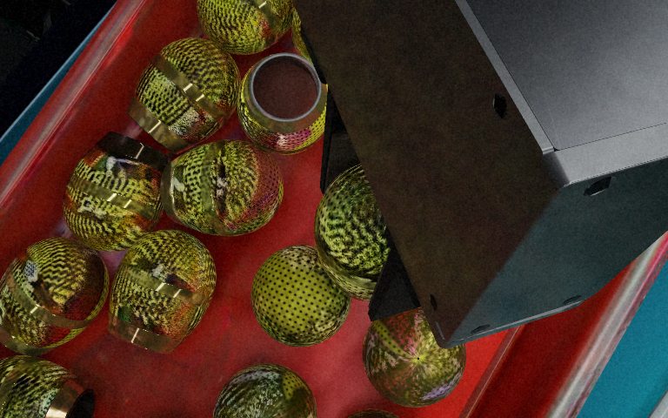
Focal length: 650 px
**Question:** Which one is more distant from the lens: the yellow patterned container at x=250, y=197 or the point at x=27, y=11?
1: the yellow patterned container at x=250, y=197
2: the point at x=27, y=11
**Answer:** 2

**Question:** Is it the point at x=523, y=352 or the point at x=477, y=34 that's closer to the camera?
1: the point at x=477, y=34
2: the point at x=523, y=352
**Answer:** 1

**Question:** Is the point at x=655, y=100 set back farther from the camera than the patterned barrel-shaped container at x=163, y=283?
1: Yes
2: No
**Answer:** 2

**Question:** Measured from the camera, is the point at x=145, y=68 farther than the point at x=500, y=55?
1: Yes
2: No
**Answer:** 1

